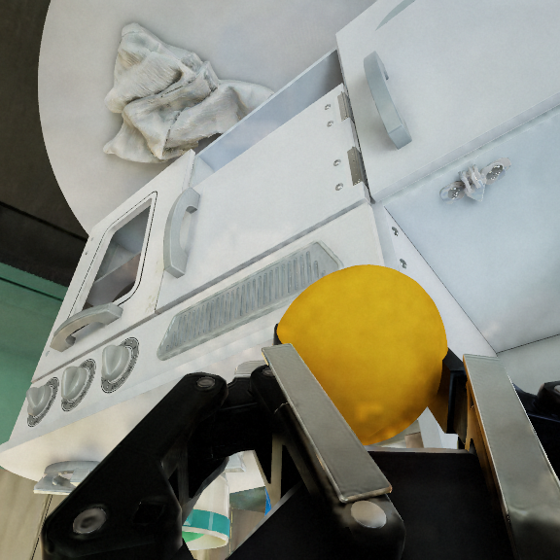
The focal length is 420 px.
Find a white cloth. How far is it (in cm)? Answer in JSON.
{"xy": [168, 82], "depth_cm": 55.8}
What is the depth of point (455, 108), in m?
0.296
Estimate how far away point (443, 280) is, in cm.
37.3
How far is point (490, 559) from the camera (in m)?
0.068
